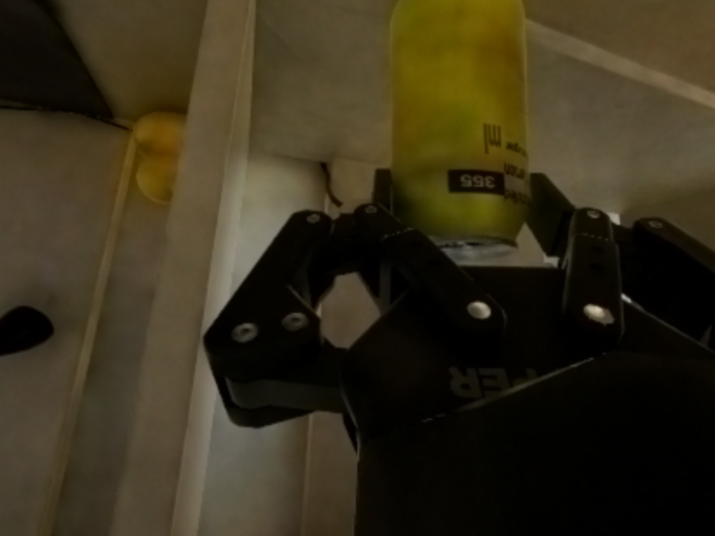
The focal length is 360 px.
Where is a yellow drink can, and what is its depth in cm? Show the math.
Pixel: (453, 116)
Endpoints: (392, 116), (526, 111)
Size in pixels = √((526 − 392)² + (116 − 111)²) = 134 px
Real size ≈ 5.7 cm
Distance from the camera = focal length × real size / size in pixels = 360 × 5.7 / 134 = 15.3 cm
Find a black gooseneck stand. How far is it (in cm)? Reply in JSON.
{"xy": [9, 338], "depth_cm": 24.0}
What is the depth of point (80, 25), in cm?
23.4
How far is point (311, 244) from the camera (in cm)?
10.5
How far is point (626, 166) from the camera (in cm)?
43.0
